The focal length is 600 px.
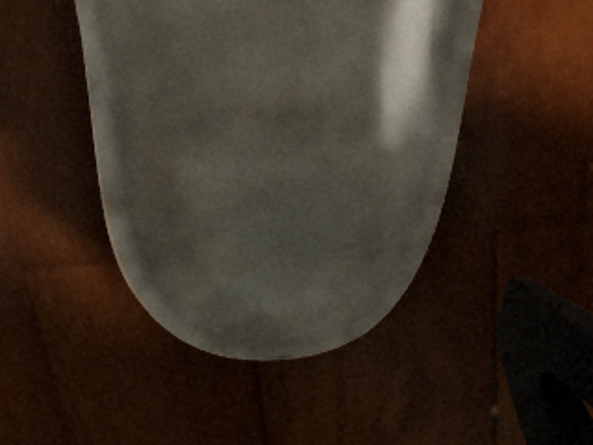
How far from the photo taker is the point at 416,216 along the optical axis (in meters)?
0.15

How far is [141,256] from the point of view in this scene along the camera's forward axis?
14.6 centimetres

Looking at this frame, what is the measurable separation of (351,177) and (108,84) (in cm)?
6.1

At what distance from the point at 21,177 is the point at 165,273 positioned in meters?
0.05

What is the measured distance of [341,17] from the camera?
0.421 feet

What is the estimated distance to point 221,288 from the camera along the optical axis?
159mm

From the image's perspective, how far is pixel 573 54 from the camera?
0.16 meters

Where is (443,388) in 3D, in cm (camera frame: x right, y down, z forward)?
(4.3, 4.9, 21.0)

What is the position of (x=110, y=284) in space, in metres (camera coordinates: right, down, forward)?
(-0.058, 0.019, 0.182)

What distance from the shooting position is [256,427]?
0.21 m

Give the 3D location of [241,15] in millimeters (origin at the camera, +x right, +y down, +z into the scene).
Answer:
(-12, -45, 125)

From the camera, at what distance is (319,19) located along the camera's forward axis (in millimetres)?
128

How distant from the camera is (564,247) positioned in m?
0.19

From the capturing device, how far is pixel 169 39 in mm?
125
